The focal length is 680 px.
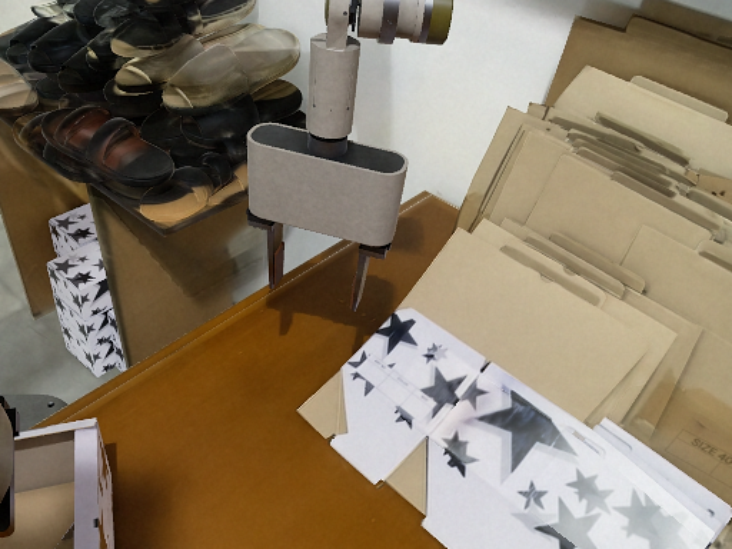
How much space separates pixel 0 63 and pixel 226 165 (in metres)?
0.539

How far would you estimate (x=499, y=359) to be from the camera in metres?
0.807

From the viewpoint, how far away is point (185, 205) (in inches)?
44.92

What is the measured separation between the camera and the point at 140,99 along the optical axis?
4.045ft

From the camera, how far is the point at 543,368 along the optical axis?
0.784m

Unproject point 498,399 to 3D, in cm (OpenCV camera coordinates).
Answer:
(15.4, 14.5, 78.6)

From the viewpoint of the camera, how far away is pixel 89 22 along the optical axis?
124.4cm

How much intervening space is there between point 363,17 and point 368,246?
21.8 centimetres

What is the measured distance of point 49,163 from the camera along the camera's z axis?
3.931 ft

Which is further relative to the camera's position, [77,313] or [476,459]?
[77,313]

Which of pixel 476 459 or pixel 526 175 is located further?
pixel 526 175

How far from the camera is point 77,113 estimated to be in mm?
1127

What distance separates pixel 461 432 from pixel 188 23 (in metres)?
0.892

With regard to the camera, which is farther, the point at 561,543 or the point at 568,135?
the point at 568,135

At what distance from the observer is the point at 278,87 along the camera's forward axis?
131.9 centimetres

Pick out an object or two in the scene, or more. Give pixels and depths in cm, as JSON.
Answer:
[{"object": "brown black sandal", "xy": [83, 142], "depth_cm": 112.4}, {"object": "star print box", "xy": [89, 332], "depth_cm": 168.0}, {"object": "flat cardboard box", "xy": [429, 406], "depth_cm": 80.4}, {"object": "cream sandal", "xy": [272, 52], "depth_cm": 126.5}]

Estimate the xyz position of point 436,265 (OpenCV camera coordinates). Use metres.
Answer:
(0.093, -0.012, 0.888)

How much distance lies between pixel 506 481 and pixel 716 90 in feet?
1.794
